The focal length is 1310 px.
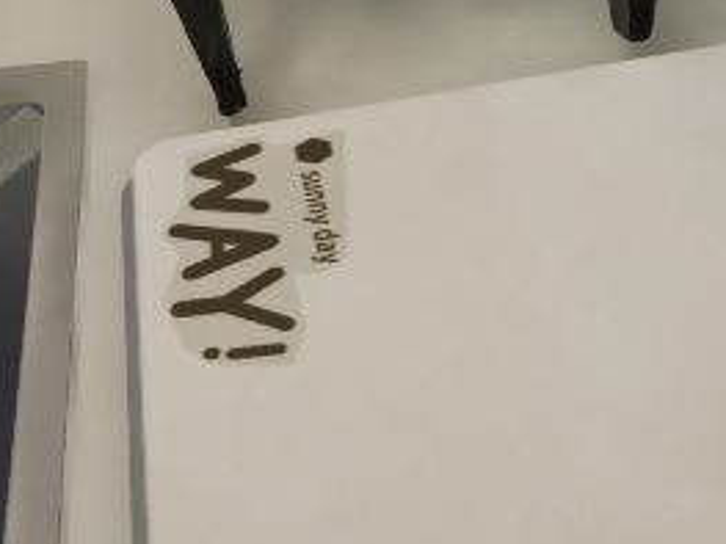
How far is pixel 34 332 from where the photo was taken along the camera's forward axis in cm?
26.4

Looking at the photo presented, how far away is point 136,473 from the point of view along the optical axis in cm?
23.2

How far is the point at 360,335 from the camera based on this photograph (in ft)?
0.792

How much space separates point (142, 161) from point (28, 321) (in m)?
0.041

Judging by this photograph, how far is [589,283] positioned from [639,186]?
0.093ft

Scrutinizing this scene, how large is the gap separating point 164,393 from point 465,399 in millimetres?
54

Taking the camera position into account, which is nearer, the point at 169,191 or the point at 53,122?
the point at 169,191

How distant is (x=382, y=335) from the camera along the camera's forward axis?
24.1 cm

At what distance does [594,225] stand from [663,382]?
40 mm

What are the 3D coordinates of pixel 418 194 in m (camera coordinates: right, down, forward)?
(0.011, -0.016, 0.265)

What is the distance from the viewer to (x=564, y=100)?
0.282 meters

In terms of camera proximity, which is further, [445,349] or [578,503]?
[445,349]

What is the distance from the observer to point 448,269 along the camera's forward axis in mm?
251

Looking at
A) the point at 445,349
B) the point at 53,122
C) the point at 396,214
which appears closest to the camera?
the point at 445,349

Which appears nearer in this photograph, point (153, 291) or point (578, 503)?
point (578, 503)

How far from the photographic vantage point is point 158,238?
0.262 metres

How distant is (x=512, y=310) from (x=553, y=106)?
59 millimetres

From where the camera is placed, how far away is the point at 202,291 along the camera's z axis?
25.2 cm

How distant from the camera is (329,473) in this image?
0.222 metres

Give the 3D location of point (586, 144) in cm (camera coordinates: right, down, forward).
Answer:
(4.7, -2.6, 27.2)

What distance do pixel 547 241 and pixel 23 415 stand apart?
0.345 feet

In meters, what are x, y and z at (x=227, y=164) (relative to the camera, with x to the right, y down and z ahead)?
(-0.028, -0.023, 0.276)

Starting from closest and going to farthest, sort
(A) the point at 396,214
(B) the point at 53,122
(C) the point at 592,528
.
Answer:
1. (C) the point at 592,528
2. (A) the point at 396,214
3. (B) the point at 53,122
